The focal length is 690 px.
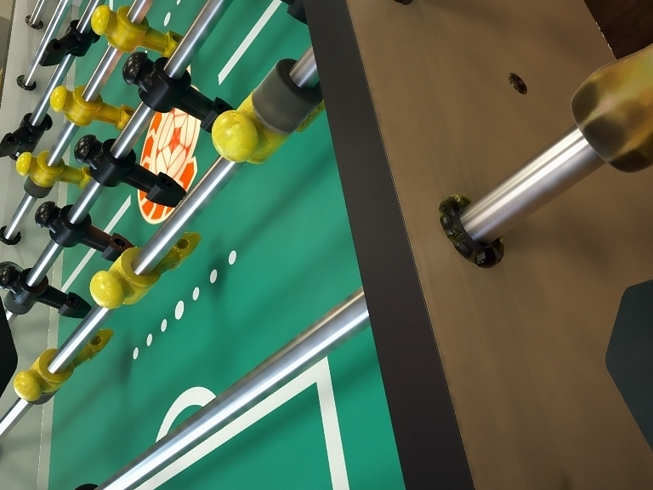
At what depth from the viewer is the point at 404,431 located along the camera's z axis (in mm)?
210

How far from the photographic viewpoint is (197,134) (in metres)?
0.676

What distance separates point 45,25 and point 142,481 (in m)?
1.001

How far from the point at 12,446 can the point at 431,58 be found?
0.712 metres

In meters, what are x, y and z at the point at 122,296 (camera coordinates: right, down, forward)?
(-0.147, 0.037, 0.495)

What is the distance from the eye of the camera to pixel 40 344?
0.883 m

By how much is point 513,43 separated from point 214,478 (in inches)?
14.18

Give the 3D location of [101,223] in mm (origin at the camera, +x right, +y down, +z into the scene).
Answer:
(-284, -27, 862)

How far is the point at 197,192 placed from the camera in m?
0.441

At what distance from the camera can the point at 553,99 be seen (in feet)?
1.277

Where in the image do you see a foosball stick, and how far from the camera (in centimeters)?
(111, 158), 61.0 centimeters

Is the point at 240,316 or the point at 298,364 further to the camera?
the point at 240,316

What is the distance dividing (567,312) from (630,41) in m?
1.065

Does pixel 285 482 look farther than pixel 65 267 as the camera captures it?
No

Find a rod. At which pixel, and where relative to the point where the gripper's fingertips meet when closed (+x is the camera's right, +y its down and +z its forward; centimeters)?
(26, 133), offset (-41.9, -16.6, 87.4)

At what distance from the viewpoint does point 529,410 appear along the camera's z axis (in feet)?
0.718

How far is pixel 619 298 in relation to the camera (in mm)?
304

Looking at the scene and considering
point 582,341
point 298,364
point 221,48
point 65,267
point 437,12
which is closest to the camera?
point 582,341

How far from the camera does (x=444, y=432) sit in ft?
0.649
